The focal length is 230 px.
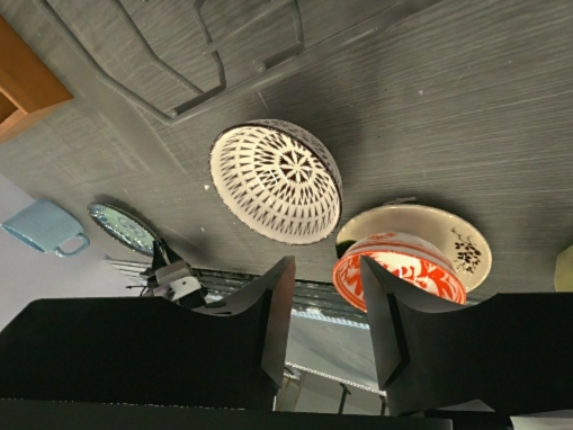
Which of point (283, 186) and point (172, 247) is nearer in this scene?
point (283, 186)

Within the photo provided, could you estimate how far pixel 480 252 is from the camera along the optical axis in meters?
0.192

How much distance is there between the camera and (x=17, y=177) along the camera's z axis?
0.585 m

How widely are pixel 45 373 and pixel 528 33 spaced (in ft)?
0.697

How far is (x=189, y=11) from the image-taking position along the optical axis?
0.632 feet

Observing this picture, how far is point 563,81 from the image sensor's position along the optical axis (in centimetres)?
12.0

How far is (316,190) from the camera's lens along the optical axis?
0.730ft

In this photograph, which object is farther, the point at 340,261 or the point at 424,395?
the point at 340,261

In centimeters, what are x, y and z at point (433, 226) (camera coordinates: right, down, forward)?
(14.2, 1.2, 20.7)

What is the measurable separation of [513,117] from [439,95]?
1.90 inches

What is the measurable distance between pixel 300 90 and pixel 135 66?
0.534ft

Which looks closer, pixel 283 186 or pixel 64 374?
pixel 64 374

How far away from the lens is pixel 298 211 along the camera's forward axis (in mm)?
238

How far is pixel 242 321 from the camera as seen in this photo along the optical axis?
0.067 metres

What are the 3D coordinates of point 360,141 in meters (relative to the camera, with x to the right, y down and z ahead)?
(0.064, -0.060, 0.194)

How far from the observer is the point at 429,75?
5.79 inches

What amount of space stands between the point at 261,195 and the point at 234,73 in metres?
0.103
